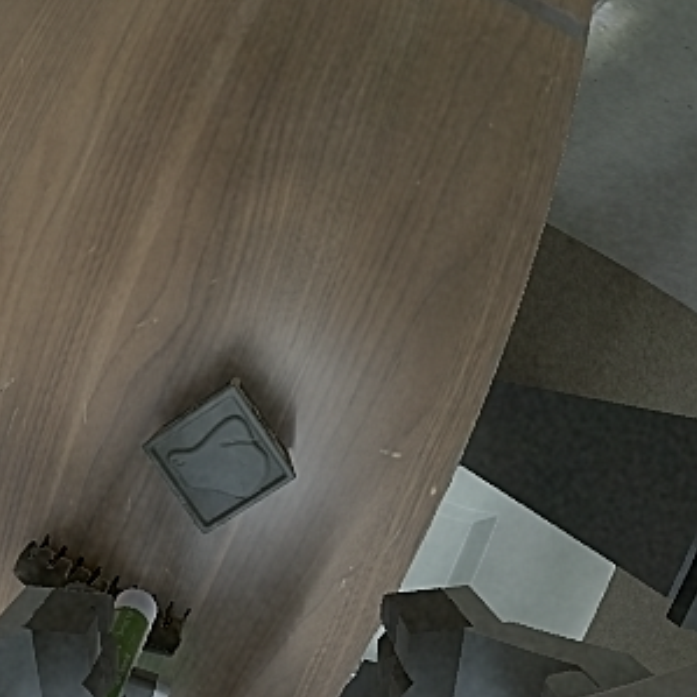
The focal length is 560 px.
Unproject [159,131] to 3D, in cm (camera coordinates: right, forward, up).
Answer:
(-10.6, 29.6, 12.6)

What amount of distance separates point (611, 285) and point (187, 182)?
1.242 meters

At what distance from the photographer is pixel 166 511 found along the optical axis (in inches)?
11.92

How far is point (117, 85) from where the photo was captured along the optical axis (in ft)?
0.955

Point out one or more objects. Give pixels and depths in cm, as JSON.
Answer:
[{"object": "dark gray block", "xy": [229, 479], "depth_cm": 25.6}]

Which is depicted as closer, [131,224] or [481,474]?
[131,224]

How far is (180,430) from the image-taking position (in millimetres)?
254

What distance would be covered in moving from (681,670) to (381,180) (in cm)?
30.3

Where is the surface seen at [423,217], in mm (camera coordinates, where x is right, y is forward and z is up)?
(45, 323, 75)

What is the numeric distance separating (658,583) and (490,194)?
32.7 centimetres

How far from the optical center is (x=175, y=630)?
10.98 inches

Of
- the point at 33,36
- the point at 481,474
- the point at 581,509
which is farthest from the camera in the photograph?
the point at 481,474

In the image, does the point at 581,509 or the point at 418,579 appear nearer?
the point at 581,509

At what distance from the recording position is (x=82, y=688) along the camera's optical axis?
0.064 m

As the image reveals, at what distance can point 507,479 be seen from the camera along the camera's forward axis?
0.698 m

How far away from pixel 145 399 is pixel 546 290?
3.718ft

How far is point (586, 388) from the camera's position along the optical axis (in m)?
1.286

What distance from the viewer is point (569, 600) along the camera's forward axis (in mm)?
907
